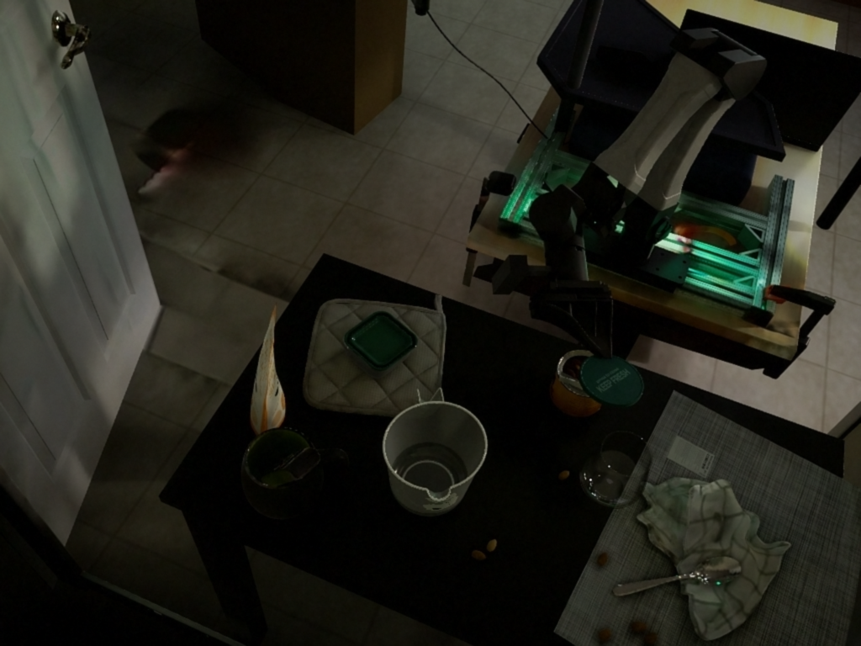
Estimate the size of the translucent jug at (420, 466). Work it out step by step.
Physical span ≈ 15.3 cm
Edge pixels: (395, 498), (467, 410)
Span in pixels = √((467 − 395)² + (498 − 410)²) = 114 px
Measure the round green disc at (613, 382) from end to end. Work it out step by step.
Physical span ≈ 8.7 cm
Edge pixels: (580, 365), (641, 396)
Span in pixels = √((641 − 580)² + (396 − 365)²) = 68 px
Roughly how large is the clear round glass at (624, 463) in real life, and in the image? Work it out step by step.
Physical span ≈ 10.9 cm
Edge pixels: (590, 498), (646, 442)
Span in pixels = √((646 − 590)² + (498 − 442)²) = 79 px
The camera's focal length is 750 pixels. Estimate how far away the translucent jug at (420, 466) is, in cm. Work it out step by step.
Depth = focal length × physical span ÷ span in pixels = 750 × 15.3 ÷ 114 = 100.7 cm
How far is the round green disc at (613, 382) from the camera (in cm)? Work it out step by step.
Depth = focal length × physical span ÷ span in pixels = 750 × 8.7 ÷ 68 = 96.0 cm
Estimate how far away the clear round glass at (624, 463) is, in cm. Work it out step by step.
Depth = focal length × physical span ÷ span in pixels = 750 × 10.9 ÷ 79 = 103.5 cm
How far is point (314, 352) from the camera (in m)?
1.164
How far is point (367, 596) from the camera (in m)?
1.041
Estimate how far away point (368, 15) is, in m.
2.382
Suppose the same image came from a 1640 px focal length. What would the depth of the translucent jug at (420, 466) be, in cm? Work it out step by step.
Depth = focal length × physical span ÷ span in pixels = 1640 × 15.3 ÷ 114 = 220.1 cm
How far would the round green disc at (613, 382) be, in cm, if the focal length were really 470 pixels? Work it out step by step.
Depth = focal length × physical span ÷ span in pixels = 470 × 8.7 ÷ 68 = 60.1 cm
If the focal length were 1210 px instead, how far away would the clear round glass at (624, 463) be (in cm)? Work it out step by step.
Depth = focal length × physical span ÷ span in pixels = 1210 × 10.9 ÷ 79 = 166.9 cm
